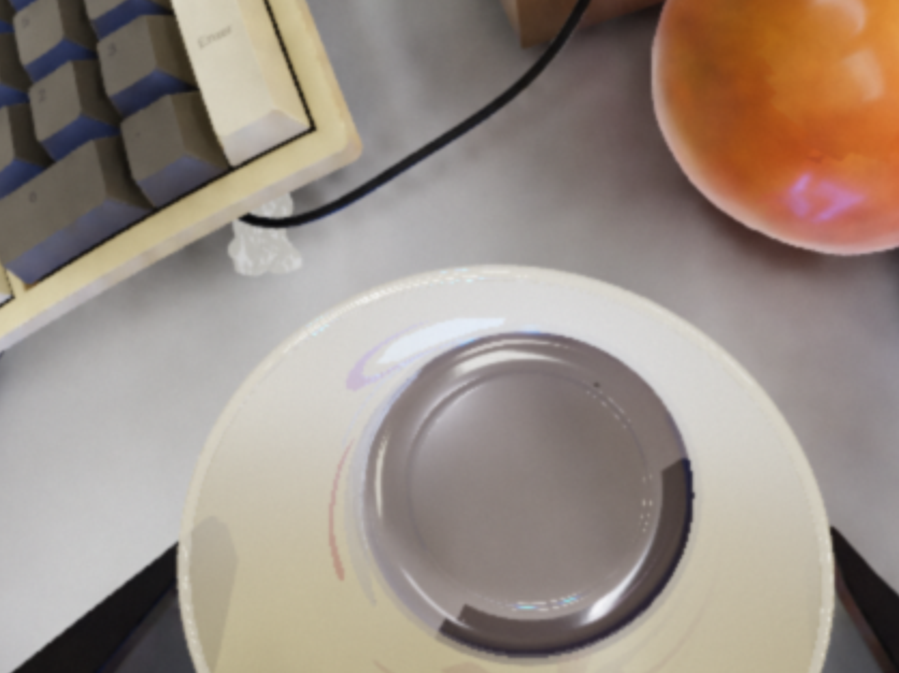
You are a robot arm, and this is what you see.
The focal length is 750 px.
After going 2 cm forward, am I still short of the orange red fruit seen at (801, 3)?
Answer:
Yes.
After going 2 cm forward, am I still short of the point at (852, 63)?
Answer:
Yes.
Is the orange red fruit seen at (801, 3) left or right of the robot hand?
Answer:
Right.
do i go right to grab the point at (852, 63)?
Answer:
Yes.
